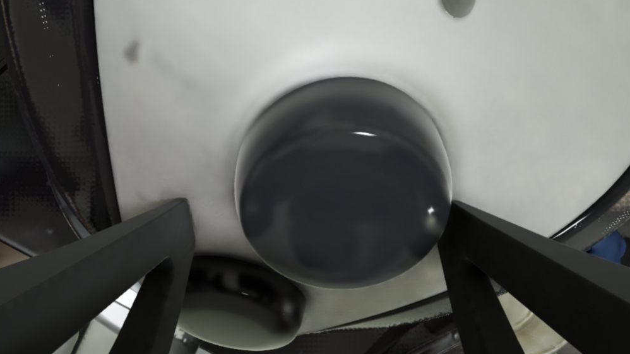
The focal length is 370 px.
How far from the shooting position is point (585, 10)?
8.3cm

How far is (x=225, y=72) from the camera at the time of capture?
7.2cm

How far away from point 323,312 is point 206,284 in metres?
0.043

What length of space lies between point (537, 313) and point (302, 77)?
0.057 metres

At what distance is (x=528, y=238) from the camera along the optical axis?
6.0 cm

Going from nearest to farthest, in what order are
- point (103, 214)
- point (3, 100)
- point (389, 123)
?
1. point (389, 123)
2. point (103, 214)
3. point (3, 100)

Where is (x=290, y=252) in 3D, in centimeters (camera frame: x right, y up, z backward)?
(-0.5, -1.6, -7.5)

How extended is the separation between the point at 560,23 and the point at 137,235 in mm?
99

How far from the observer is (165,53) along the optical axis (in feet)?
0.235

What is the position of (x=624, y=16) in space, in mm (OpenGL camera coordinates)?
(75, 39, -89)

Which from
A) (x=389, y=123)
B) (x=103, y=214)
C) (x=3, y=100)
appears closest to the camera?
(x=389, y=123)

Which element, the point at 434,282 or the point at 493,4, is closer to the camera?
the point at 493,4

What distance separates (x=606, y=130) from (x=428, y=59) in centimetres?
5.4

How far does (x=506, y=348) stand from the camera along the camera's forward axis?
2.81 inches

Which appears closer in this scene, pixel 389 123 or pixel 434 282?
pixel 389 123

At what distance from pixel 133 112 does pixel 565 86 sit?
98 millimetres

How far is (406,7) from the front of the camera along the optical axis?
0.072 m

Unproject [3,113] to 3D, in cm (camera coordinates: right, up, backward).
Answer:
(-25.4, 5.2, -29.8)

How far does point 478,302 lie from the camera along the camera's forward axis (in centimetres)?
7.7

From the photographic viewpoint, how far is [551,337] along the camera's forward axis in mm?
405

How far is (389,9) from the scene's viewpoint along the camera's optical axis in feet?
0.233

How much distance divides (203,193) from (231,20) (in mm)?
41

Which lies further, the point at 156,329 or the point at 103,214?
the point at 103,214
